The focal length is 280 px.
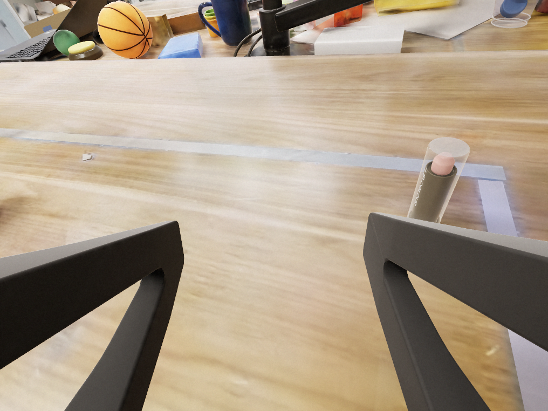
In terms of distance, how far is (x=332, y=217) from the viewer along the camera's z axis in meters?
0.226

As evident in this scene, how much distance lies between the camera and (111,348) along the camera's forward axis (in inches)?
2.34

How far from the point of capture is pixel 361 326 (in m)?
0.168

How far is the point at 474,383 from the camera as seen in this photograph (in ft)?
0.466

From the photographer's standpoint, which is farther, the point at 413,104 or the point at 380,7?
the point at 380,7

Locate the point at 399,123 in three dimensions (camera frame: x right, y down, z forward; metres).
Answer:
(0.133, -0.087, 0.298)

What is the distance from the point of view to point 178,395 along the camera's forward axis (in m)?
0.157

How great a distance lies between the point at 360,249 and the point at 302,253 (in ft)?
0.136

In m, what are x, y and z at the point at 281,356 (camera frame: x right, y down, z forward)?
(0.005, 0.087, 0.163)

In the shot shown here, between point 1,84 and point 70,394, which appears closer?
point 70,394

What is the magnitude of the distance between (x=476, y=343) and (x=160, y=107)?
43.2 cm

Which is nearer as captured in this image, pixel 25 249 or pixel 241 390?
pixel 241 390

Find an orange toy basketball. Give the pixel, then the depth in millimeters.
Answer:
(121, 20), 628 millimeters

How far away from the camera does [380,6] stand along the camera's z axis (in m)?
0.677

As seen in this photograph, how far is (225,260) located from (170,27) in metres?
0.758

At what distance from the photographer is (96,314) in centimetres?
19.8

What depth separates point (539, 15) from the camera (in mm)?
545

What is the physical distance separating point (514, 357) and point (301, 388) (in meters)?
0.112
